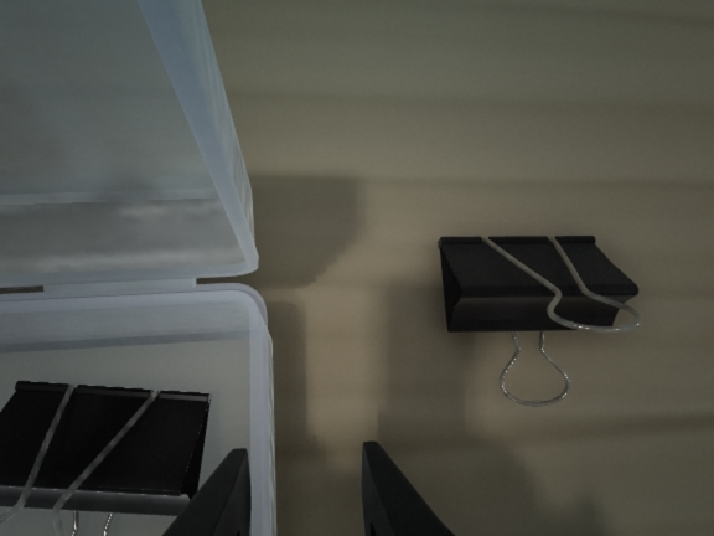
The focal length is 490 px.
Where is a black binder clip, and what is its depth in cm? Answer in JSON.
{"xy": [42, 457], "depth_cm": 10.9}
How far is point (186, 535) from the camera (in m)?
0.068
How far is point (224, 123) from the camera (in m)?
0.069
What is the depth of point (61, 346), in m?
0.138
